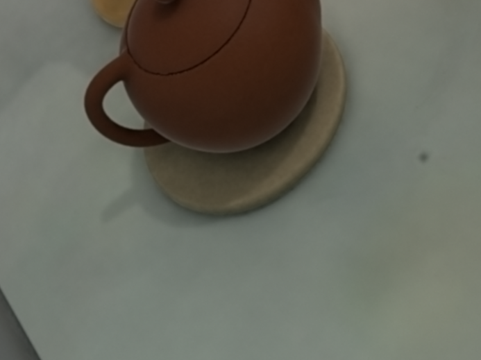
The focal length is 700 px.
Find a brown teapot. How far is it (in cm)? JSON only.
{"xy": [275, 44], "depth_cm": 26.3}
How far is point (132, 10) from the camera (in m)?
0.29
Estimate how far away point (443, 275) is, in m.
0.26
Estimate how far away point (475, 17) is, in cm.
29.0
